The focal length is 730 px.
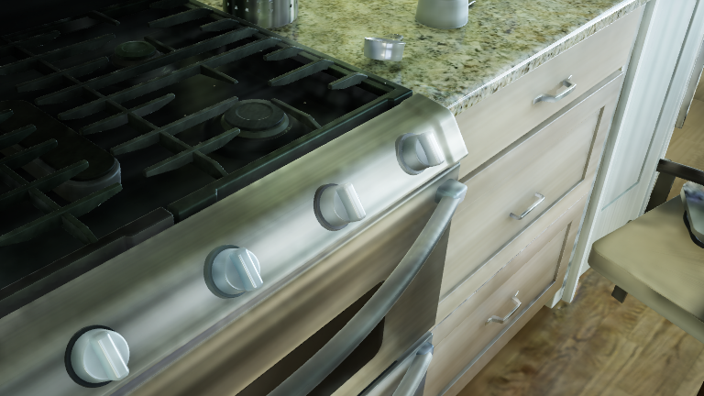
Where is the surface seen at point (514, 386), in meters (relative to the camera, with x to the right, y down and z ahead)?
(0.387, 0.449, 1.748)

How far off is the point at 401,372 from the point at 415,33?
0.518 m

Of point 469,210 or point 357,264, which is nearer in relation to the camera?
point 357,264

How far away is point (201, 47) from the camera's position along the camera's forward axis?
3.283ft

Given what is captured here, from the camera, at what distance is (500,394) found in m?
1.725

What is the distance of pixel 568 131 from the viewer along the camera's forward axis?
1.408m

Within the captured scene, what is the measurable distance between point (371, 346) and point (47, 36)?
604 millimetres

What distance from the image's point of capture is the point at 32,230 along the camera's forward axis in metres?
0.661

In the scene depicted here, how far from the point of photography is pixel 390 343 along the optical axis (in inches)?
39.60

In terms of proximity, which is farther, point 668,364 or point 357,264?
point 668,364

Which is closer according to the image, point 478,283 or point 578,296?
point 478,283

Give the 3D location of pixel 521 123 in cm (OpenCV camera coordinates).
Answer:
(27.9, -12.3, 121.1)

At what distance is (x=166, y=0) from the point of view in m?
1.120

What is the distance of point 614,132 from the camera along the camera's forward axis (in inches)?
66.53

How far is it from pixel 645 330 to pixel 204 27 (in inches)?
56.64

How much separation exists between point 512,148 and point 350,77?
0.411m

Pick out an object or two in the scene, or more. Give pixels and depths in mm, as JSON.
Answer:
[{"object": "burner cap", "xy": [130, 49], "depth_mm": 1037}, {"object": "stove knob", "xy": [339, 209], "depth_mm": 744}, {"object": "drawer", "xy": [514, 282], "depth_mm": 1571}]

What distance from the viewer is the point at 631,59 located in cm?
159.0
